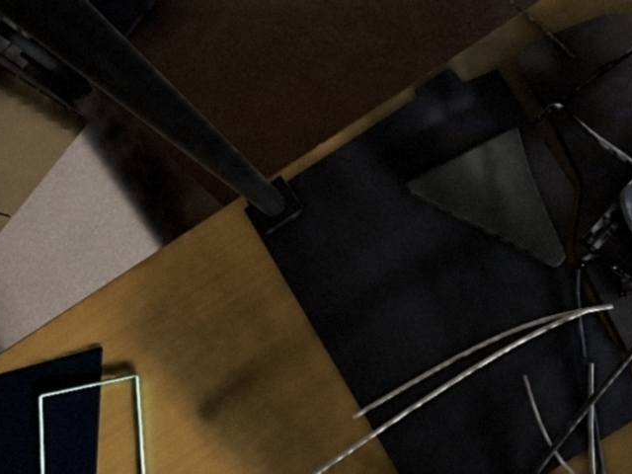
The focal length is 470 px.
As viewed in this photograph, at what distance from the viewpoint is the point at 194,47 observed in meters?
1.61

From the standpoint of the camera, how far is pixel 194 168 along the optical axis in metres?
1.52

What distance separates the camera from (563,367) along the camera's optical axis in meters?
0.53

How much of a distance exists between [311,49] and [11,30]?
2.797 feet

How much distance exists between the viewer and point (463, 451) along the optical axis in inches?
21.16

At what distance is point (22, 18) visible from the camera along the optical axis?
0.23 m

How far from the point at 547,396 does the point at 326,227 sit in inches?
13.19

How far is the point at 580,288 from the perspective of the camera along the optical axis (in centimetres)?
54.5

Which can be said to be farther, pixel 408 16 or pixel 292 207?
pixel 408 16

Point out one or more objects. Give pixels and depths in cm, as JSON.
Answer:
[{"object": "dark grey slab", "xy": [485, 180], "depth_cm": 57.4}]

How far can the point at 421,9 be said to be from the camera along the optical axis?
146.6cm

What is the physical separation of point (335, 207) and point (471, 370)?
0.26 metres

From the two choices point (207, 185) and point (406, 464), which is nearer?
point (406, 464)

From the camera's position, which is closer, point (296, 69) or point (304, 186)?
point (304, 186)

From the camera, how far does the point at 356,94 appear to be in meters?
1.46

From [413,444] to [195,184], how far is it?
3.814 ft

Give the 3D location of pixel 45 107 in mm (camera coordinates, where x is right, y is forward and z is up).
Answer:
(-802, 1421, 387)

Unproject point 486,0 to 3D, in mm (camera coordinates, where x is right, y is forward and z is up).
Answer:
(530, 1428, 736)
